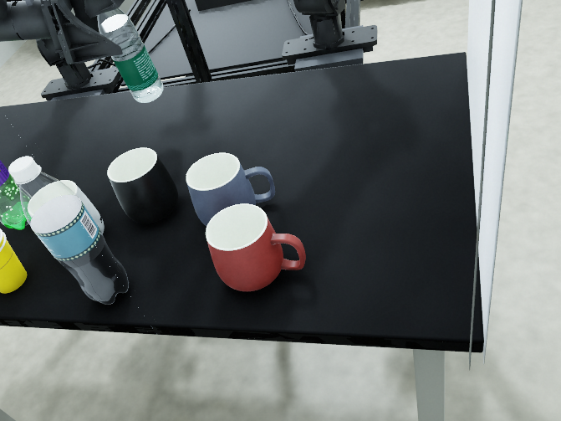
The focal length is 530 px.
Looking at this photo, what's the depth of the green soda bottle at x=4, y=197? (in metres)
0.881 m

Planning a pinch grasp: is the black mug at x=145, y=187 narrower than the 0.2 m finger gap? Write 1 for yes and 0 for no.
1

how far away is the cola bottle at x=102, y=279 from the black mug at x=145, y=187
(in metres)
0.163 m

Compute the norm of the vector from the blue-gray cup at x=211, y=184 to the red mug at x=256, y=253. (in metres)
0.216 m

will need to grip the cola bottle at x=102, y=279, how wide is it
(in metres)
0.068 m

